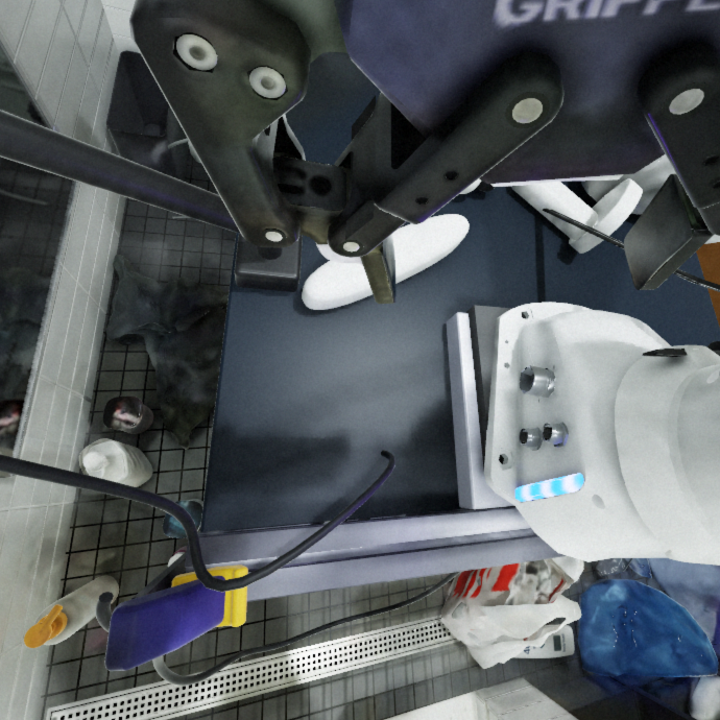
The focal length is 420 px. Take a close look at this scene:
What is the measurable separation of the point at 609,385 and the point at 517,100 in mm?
249

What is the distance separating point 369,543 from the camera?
12.42 inches

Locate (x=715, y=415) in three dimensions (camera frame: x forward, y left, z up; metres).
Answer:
(0.183, -0.174, -0.027)

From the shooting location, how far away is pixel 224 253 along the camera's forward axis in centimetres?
132.6

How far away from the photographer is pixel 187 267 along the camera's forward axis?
1294 millimetres

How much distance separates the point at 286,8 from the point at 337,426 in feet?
1.031

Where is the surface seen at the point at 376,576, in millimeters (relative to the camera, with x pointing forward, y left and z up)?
(311, -16, -147)

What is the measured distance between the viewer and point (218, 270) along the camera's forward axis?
1.309m

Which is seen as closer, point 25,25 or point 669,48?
point 669,48

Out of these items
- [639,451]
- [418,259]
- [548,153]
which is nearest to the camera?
[548,153]

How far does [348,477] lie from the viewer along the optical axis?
350 mm

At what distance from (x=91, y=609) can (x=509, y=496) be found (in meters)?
0.921

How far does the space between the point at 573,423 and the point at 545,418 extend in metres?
0.033

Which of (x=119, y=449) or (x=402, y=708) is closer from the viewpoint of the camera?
(x=119, y=449)

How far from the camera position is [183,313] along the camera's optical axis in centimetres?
117.2

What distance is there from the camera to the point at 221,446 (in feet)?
1.112

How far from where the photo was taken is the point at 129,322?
45.42 inches
